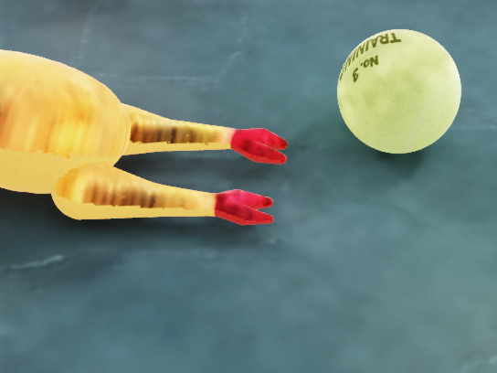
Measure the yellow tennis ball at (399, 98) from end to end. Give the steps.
Actual size ~ 6.5 cm
Edge pixels: (399, 29), (399, 153)
Apparent size = 153 - 29 = 124 px
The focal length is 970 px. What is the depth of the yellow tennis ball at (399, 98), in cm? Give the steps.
Depth = focal length * actual size / apparent size = 970 * 6.5 / 124 = 50.8 cm
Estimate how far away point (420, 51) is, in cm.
50.1
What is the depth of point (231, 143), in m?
0.517
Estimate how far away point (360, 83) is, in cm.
50.3
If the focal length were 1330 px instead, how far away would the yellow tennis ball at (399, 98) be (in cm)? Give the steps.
Depth = focal length * actual size / apparent size = 1330 * 6.5 / 124 = 69.7 cm
